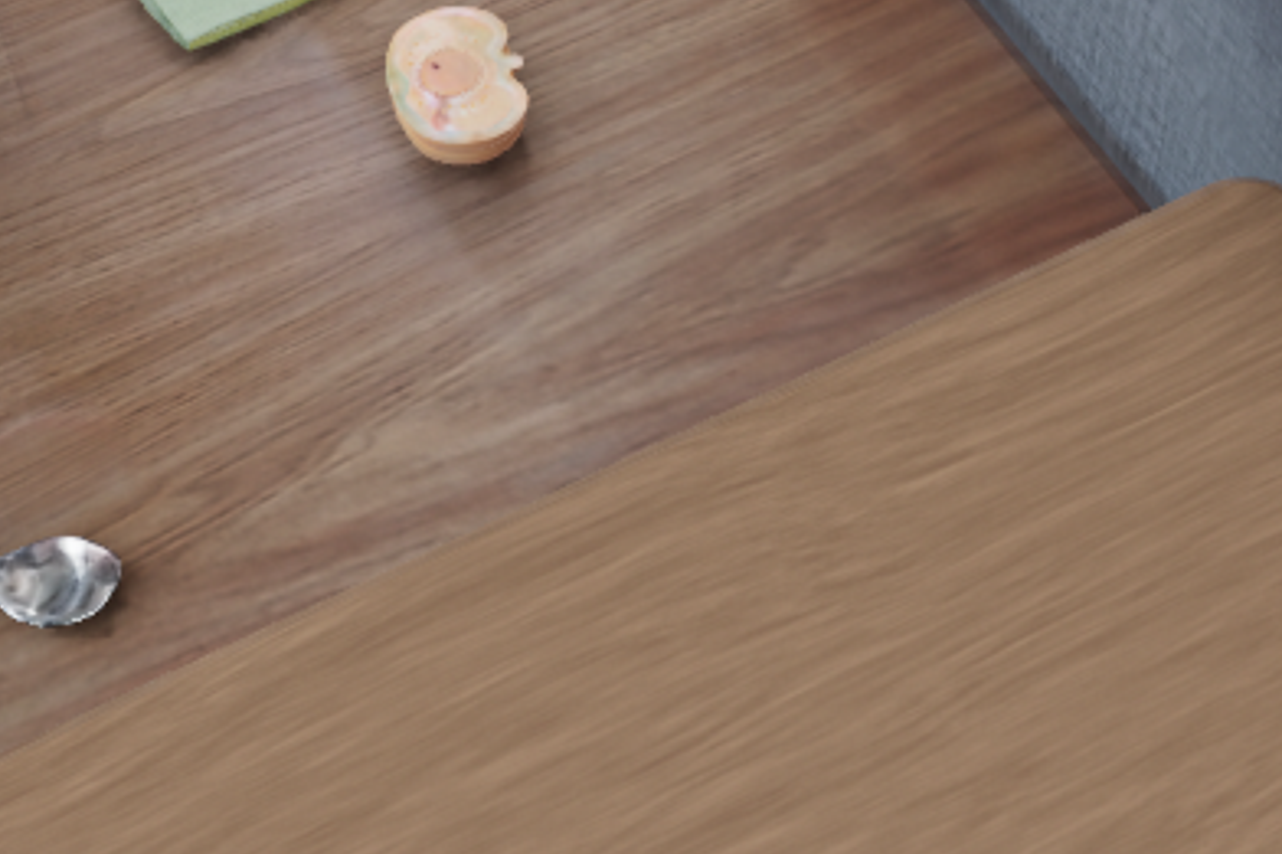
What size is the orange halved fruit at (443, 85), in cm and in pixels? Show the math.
True size ~ 4.6 cm
Endpoints: (389, 85), (522, 85)
Size in pixels = 522 - 389 = 133 px
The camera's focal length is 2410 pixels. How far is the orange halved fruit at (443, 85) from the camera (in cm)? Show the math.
Depth = focal length * true size / size in pixels = 2410 * 4.6 / 133 = 83.4 cm
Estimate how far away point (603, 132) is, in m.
0.85
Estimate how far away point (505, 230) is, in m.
0.83
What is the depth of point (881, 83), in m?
0.85
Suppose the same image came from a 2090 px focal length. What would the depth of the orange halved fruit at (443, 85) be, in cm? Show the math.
Depth = focal length * true size / size in pixels = 2090 * 4.6 / 133 = 72.3 cm
